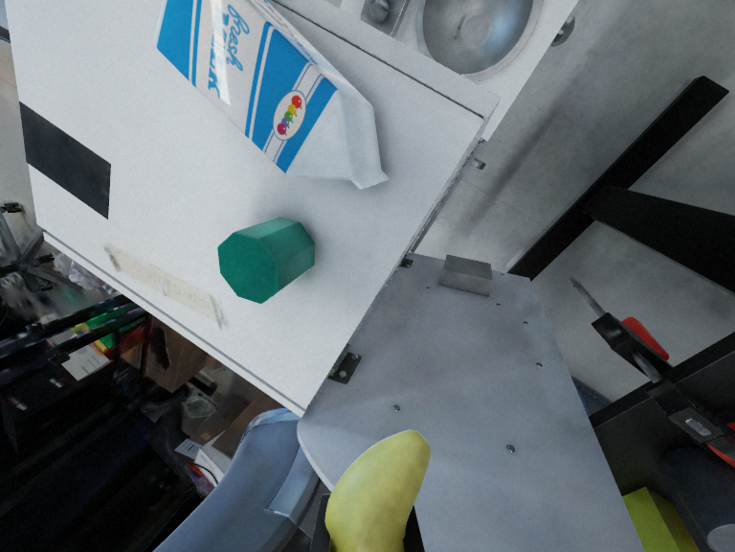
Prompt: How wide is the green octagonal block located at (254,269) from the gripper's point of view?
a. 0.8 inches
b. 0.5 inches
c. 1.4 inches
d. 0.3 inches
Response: c. 1.4 inches

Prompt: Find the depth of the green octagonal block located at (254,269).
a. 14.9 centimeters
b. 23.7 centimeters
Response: a. 14.9 centimeters

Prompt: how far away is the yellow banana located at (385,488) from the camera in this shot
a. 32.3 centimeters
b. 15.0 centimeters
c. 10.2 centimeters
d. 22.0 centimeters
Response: c. 10.2 centimeters

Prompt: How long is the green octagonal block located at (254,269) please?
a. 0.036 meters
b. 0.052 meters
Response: b. 0.052 meters

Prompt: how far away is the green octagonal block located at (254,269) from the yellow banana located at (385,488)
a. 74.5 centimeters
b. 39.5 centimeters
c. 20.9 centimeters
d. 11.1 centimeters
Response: d. 11.1 centimeters

